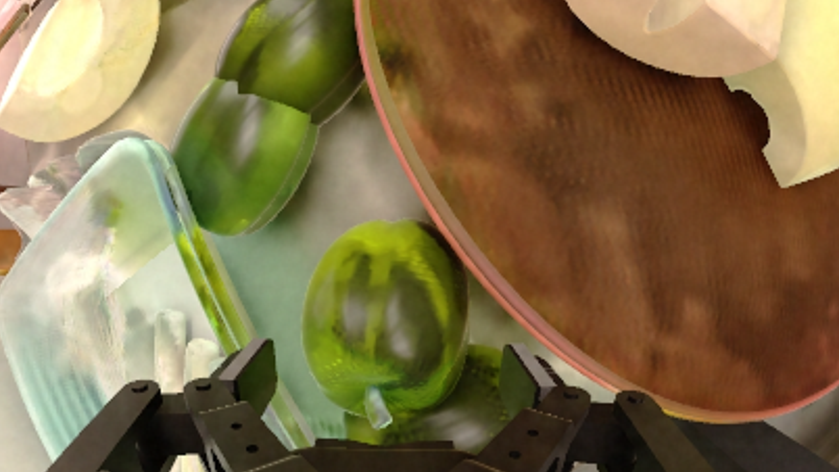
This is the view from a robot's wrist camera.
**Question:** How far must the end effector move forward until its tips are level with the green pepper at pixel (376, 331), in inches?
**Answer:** approx. 0.3 in

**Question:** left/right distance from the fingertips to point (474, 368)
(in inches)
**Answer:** 1.6 in right

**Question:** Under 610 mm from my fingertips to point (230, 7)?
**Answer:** yes

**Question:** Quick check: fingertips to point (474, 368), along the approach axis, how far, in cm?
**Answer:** approx. 3.4 cm

